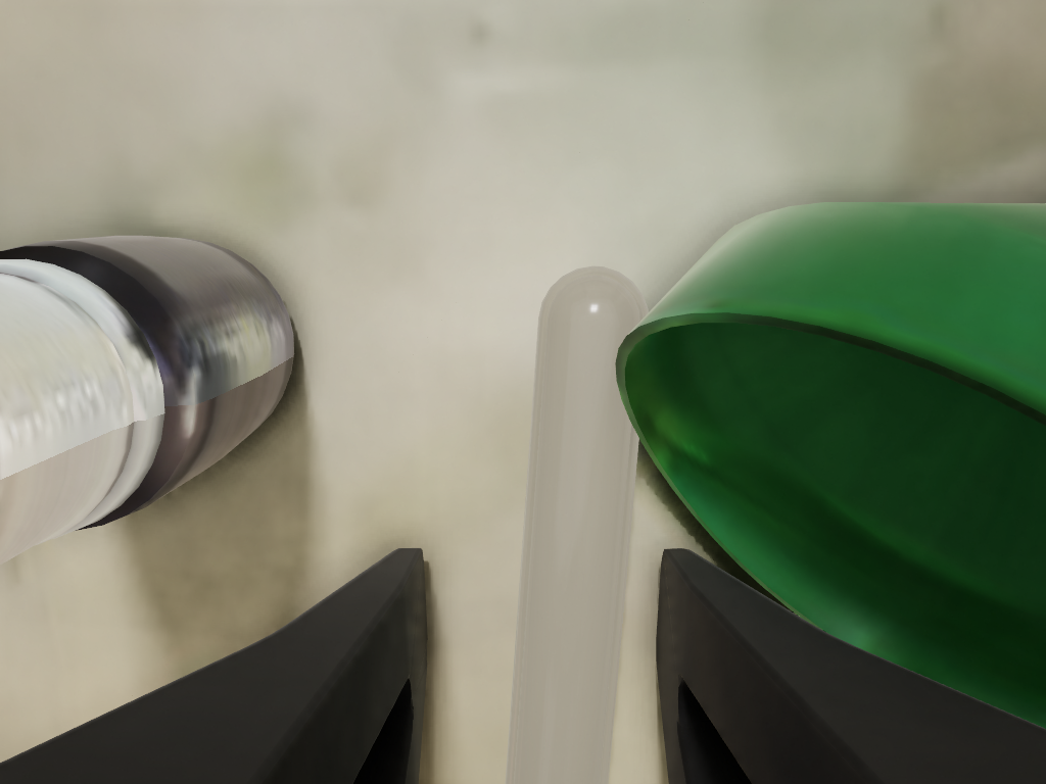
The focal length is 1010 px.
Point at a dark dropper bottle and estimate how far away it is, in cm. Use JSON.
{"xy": [207, 350], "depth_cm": 7.7}
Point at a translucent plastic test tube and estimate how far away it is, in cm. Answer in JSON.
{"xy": [569, 470], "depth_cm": 9.7}
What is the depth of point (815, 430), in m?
0.11
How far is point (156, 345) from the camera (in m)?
0.07
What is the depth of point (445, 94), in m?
0.10
